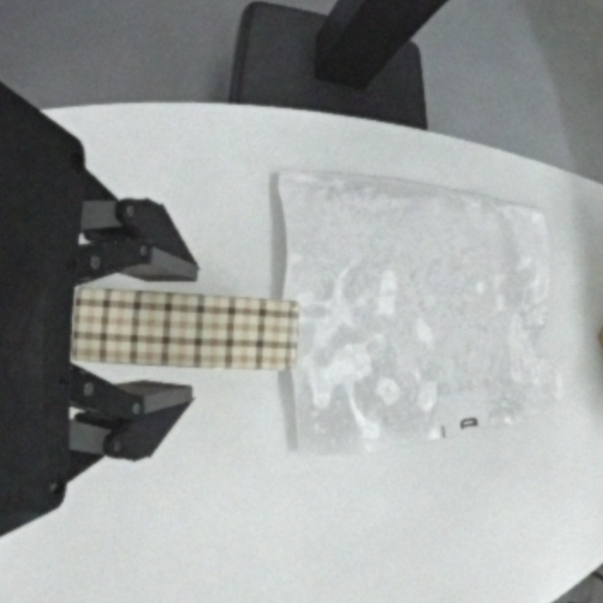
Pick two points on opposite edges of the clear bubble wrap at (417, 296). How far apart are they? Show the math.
Physical size ≈ 21.2 cm
Edges: (406, 180), (432, 441)
Size in the image = √((432 - 406)² + (441 - 180)²) = 262 px
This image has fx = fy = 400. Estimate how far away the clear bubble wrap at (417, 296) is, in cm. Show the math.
Depth = focal length · physical size / size in the image = 400 · 21.2 / 262 = 32.4 cm
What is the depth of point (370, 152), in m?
0.310
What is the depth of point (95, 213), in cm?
9.4
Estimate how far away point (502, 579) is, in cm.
37.0
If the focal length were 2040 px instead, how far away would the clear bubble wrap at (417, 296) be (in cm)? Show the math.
Depth = focal length · physical size / size in the image = 2040 · 21.2 / 262 = 165.1 cm
